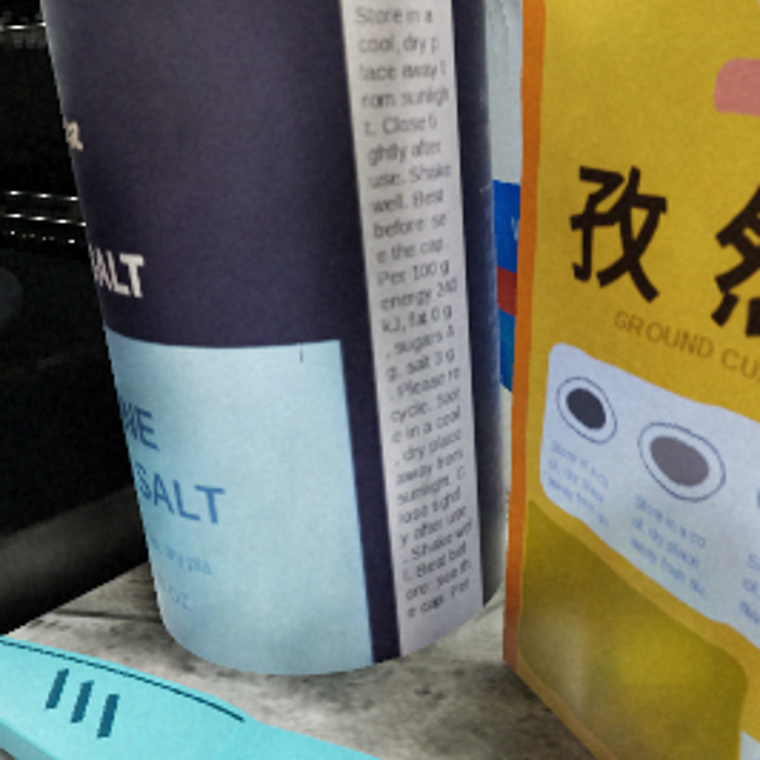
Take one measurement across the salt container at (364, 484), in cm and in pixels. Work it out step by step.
Actual span ~ 7.7 cm
Edge pixels: (103, 316), (496, 302)
Span in pixels = sqrt((496 - 103)**2 + (316 - 302)**2) = 393 px
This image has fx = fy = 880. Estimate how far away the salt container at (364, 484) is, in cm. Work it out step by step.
Distance from the camera = focal length * actual span / span in pixels = 880 * 7.7 / 393 = 17.2 cm
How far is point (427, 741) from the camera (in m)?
0.164
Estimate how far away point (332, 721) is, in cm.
17.0
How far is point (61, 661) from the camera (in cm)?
17.6
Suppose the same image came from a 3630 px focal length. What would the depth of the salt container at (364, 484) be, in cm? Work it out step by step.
Distance from the camera = focal length * actual span / span in pixels = 3630 * 7.7 / 393 = 71.1 cm
